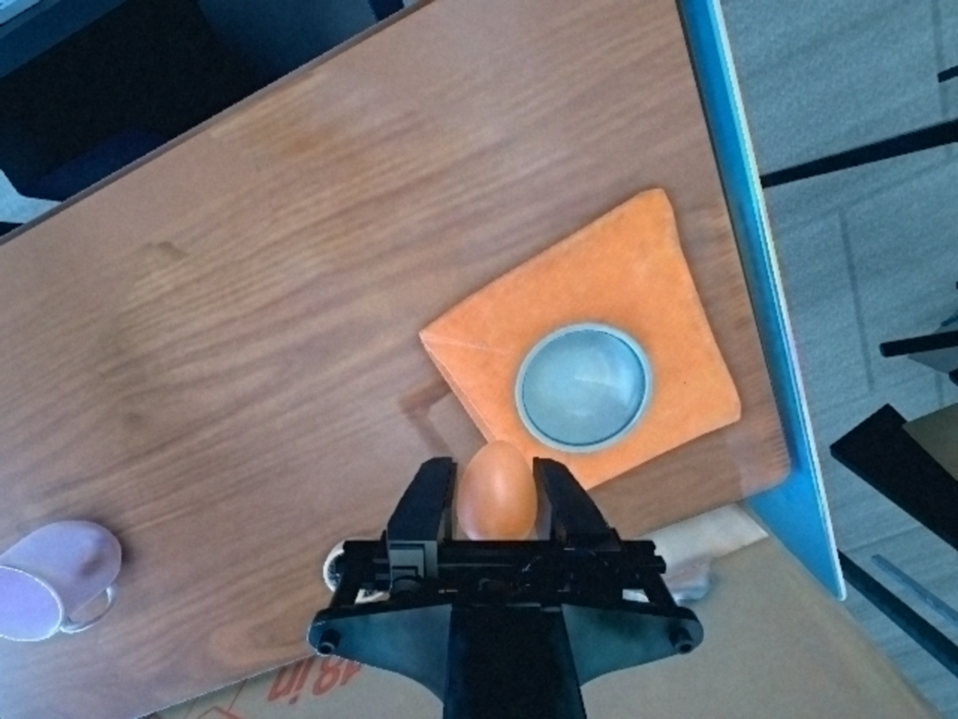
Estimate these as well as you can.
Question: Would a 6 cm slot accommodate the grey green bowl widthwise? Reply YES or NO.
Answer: NO

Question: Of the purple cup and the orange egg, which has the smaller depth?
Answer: I'd say the orange egg.

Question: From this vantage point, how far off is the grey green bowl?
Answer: About 21.1 cm from the camera.

